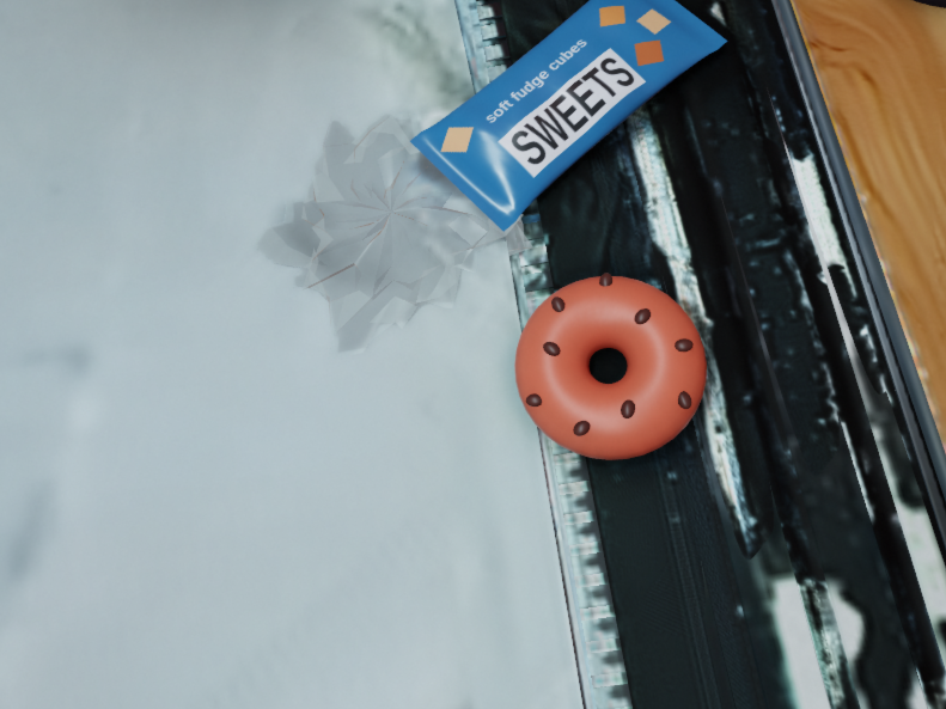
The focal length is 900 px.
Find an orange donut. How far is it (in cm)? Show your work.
Position in the image: (553, 349)
Opposite edges: (543, 301), (677, 435)
Apparent span = √((677 - 543)² + (435 - 301)²) = 190 px
Physical span ≈ 6.8 cm
Depth = focal length × physical span / apparent span = 900 × 6.8 / 190 = 32.2 cm
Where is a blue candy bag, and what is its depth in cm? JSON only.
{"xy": [541, 140], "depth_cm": 36.4}
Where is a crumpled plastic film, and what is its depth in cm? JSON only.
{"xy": [400, 243], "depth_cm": 36.7}
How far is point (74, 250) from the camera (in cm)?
39.9
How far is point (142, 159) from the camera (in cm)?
40.9
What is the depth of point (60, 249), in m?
0.401
